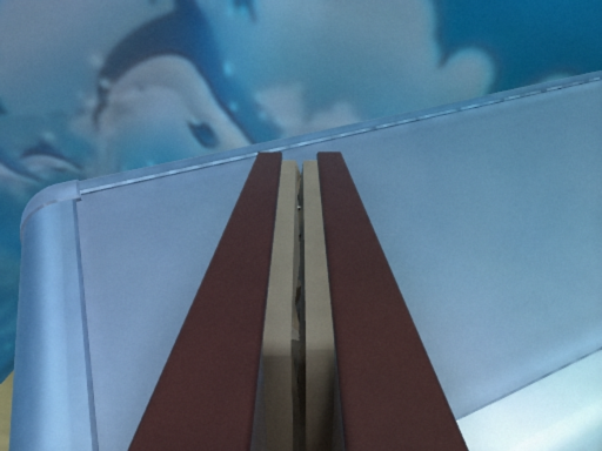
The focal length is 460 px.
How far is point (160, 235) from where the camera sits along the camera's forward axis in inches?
3.42

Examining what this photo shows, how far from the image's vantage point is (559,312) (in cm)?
7.2

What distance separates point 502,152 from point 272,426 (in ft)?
0.32

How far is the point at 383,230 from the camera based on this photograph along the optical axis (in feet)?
0.29

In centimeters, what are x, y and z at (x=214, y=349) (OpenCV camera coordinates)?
(-0.6, 0.8, 3.0)

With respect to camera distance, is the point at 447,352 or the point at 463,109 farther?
the point at 463,109

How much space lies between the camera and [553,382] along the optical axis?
0.06 metres

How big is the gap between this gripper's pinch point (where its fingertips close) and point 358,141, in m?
0.05

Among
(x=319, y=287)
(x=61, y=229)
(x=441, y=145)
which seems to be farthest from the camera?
(x=441, y=145)

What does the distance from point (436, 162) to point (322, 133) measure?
2.9 cm

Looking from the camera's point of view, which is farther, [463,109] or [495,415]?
[463,109]

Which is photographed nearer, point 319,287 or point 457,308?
point 319,287

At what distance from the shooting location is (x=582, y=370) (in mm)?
62

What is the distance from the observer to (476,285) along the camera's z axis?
7.6cm

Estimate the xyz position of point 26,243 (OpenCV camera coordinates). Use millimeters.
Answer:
(-52, 3, 88)

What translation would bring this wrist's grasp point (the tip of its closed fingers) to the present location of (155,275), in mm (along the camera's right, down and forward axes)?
(-24, 8, 7)

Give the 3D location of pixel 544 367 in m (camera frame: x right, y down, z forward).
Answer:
(0.034, 0.020, 0.064)

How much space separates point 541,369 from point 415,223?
3.4 cm

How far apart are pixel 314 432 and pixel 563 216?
0.08m

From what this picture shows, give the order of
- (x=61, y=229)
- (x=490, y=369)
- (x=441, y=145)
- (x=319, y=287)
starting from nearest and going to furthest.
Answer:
(x=319, y=287), (x=490, y=369), (x=61, y=229), (x=441, y=145)

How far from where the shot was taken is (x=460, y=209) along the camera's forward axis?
0.09m

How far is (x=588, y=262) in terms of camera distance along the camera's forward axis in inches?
3.17

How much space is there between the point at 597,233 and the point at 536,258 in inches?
0.63

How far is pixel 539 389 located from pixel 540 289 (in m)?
0.02

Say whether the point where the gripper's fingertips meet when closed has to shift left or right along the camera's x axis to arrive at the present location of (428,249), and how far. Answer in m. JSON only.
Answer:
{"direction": "right", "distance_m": 0.023}

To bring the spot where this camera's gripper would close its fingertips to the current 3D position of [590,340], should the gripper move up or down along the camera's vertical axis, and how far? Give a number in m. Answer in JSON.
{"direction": "down", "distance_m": 0.016}

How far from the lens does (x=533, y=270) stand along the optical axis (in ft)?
0.26
